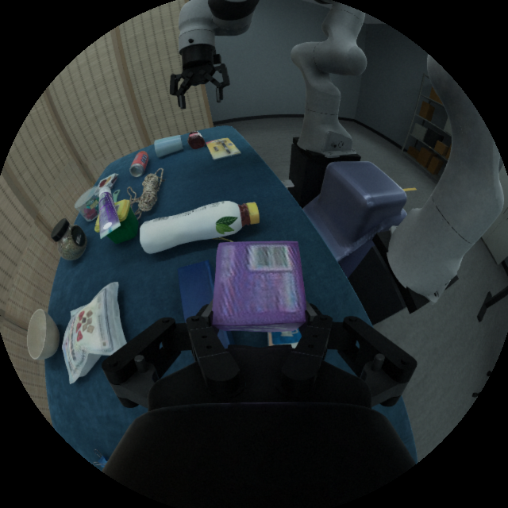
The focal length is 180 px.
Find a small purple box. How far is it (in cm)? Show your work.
Location: (265, 272)
Opposite edges: (214, 286), (304, 286)
Size in the image = 304 − 214 = 90 px
True size ≈ 6.6 cm
Depth = focal length × true size / size in the image = 180 × 6.6 / 90 = 13.2 cm
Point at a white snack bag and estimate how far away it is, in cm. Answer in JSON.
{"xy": [100, 326], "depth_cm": 19.8}
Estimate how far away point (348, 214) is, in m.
0.441
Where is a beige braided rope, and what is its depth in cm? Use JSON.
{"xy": [148, 198], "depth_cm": 38.2}
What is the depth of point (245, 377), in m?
0.058
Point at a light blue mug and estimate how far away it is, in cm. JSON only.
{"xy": [174, 145], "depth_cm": 57.4}
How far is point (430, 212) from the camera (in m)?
0.176
